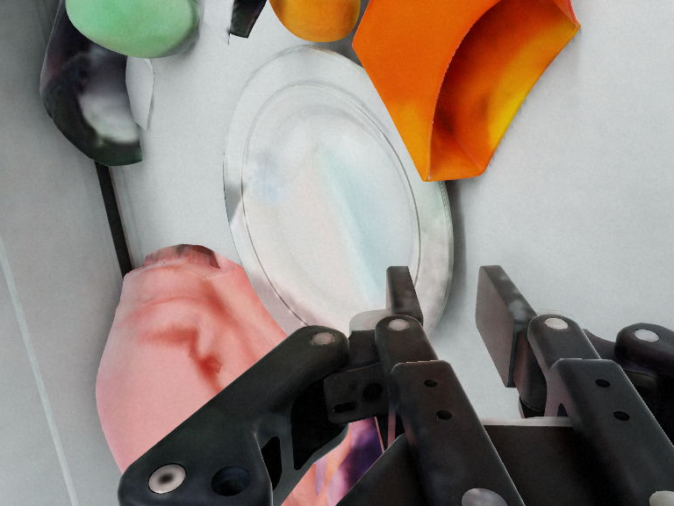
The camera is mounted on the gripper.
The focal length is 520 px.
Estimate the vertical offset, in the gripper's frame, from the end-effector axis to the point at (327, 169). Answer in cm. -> Looks like 1.9 cm up.
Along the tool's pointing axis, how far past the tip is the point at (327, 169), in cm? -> It's 10.0 cm.
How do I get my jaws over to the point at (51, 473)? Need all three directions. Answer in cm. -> Move the gripper 28.7 cm left, 26.9 cm down and 19.6 cm forward.
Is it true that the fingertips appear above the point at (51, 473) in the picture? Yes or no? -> Yes.
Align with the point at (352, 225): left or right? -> Left!
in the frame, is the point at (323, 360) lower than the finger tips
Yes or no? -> Yes.
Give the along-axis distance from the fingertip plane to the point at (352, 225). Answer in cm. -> Around 8.8 cm forward.
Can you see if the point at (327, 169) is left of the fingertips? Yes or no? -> Yes
